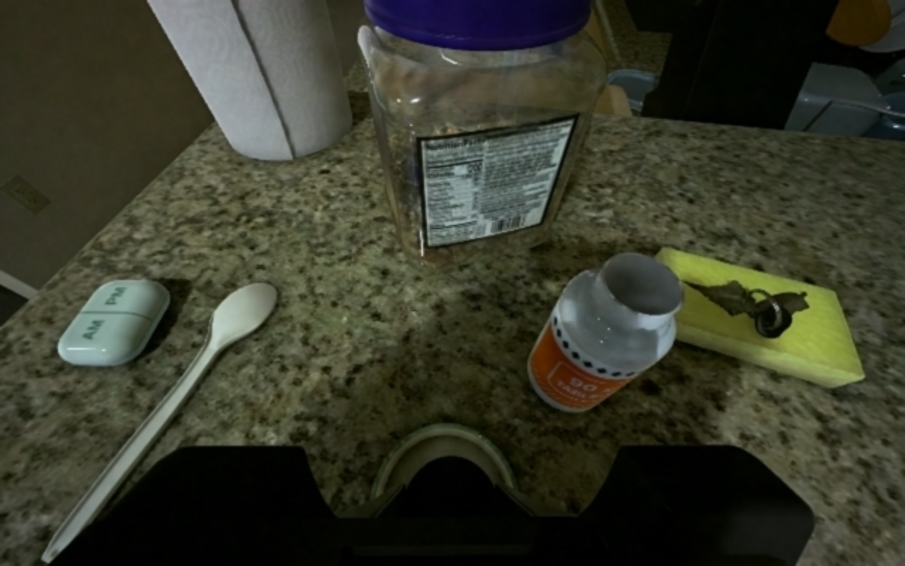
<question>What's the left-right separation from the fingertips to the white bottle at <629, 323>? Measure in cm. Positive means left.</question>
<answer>-7.1</answer>
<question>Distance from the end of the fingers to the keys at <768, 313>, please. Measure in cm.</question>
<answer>23.1</answer>
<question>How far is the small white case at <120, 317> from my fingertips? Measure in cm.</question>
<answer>22.9</answer>
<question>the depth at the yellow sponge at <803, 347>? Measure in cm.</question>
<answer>20.8</answer>
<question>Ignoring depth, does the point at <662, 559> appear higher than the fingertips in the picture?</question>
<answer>no</answer>
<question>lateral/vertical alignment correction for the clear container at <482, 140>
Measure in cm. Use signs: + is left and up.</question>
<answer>(-1.9, 14.6)</answer>
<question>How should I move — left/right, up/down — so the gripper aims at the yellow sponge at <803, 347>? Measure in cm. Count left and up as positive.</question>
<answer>(-22.5, 2.6)</answer>
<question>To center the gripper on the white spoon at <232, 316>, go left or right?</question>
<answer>left</answer>
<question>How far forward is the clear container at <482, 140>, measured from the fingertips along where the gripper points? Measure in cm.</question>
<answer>8.2</answer>
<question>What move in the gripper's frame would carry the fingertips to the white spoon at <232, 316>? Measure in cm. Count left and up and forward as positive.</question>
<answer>(14.3, 4.0, 9.7)</answer>
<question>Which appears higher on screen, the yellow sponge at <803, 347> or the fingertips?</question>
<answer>the yellow sponge at <803, 347></answer>
